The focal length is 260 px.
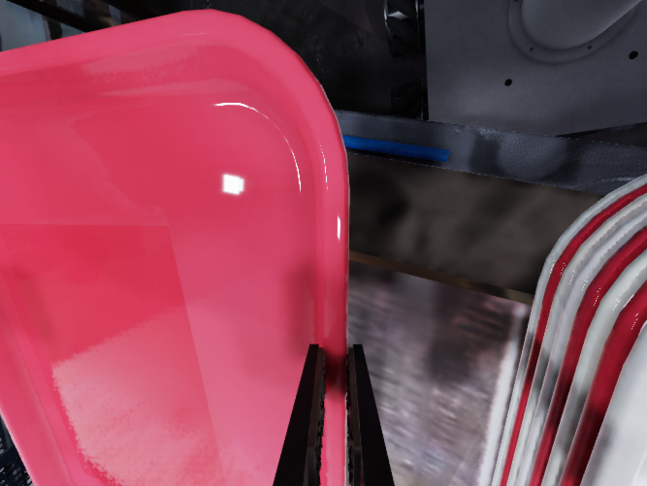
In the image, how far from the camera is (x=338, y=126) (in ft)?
0.295

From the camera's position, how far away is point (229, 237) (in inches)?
5.49

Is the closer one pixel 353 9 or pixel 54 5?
pixel 353 9

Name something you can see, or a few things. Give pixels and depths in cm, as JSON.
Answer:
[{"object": "blue rod", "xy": [409, 151], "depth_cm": 31.2}, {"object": "black plastic crate", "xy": [4, 459], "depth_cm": 38.3}]

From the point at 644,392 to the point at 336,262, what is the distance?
93mm

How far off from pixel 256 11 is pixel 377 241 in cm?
101.7

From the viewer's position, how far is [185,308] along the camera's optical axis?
0.165 m

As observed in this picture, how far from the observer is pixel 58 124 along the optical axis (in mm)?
163

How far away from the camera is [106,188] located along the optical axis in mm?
163

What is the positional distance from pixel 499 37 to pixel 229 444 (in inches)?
29.15

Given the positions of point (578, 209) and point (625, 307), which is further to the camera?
point (578, 209)

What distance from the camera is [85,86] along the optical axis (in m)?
0.137

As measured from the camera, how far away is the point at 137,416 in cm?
21.9

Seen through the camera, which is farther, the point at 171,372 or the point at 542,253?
the point at 542,253

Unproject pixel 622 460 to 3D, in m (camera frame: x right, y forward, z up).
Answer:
(0.086, 0.069, -0.062)

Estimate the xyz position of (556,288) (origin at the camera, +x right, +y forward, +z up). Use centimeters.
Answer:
(10.4, 11.1, -2.0)

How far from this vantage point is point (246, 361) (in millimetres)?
158
